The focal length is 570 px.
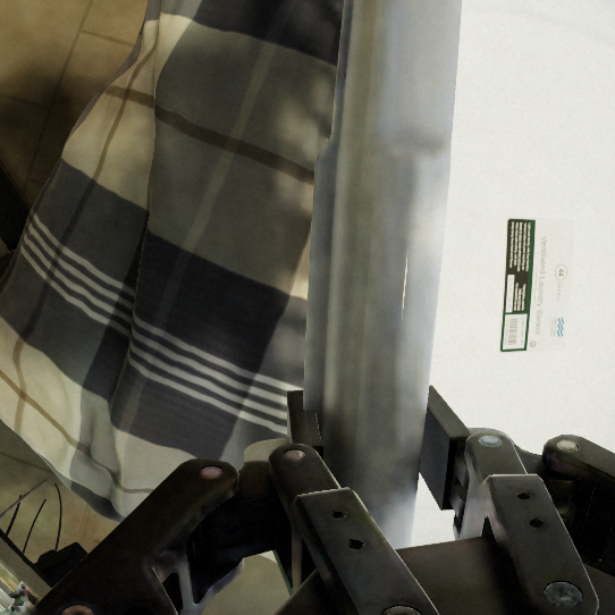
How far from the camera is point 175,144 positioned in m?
0.381

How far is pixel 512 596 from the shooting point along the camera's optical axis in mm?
79

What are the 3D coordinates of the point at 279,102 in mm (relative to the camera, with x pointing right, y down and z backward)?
(-17, -138, -367)

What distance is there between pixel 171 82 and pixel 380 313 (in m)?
0.322

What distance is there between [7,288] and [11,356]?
0.070 m

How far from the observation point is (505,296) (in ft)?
1.343

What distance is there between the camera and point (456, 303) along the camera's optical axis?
40.4 centimetres

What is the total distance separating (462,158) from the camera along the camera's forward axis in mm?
383

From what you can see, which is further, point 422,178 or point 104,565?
point 422,178

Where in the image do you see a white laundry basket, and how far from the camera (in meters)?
[515,78], 0.378 meters

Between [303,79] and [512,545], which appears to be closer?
[512,545]

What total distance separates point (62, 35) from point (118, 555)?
110.6 centimetres

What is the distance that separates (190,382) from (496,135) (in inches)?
11.20

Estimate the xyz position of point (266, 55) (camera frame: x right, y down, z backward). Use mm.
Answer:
(-26, -173, -363)

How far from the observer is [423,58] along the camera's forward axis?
0.119 metres

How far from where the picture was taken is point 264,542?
0.117 meters

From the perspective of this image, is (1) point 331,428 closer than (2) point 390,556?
No

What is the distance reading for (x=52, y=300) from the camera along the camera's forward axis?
17.76 inches
